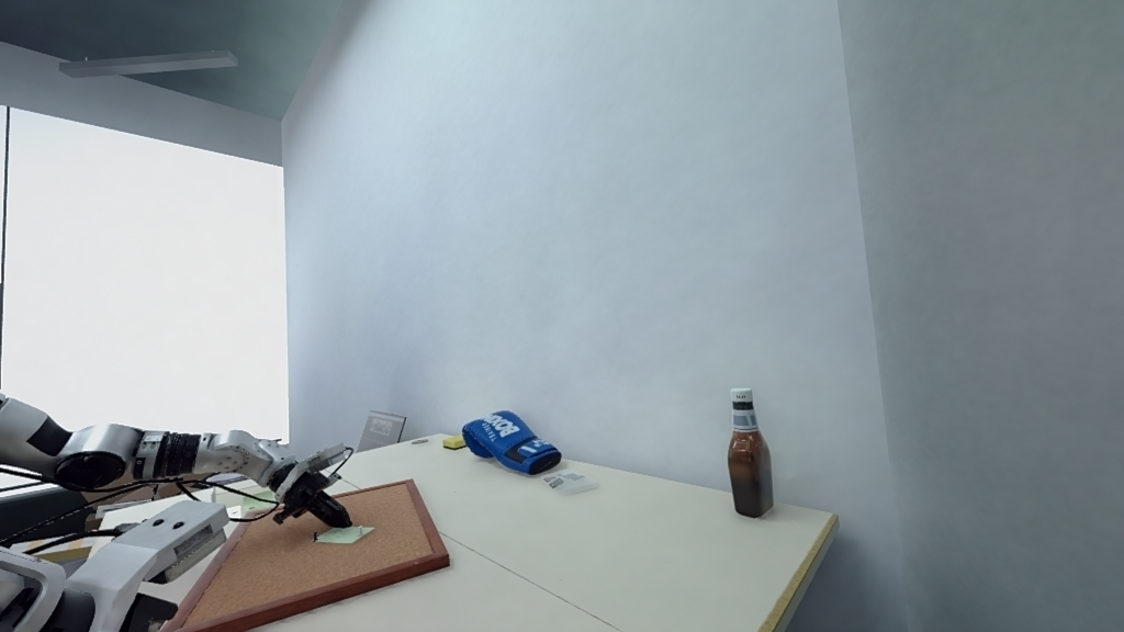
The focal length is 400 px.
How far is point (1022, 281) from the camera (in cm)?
38.5
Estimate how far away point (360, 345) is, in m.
2.016
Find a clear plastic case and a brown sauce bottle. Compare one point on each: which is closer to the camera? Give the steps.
Clear plastic case: at (577, 482), depth ≈ 79.9 cm
Brown sauce bottle: at (751, 467), depth ≈ 60.2 cm
Depths: 60.2 < 79.9
Closer to the camera: brown sauce bottle
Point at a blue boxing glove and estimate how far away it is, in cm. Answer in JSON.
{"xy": [524, 448], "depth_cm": 93.2}
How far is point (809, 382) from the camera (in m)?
0.640
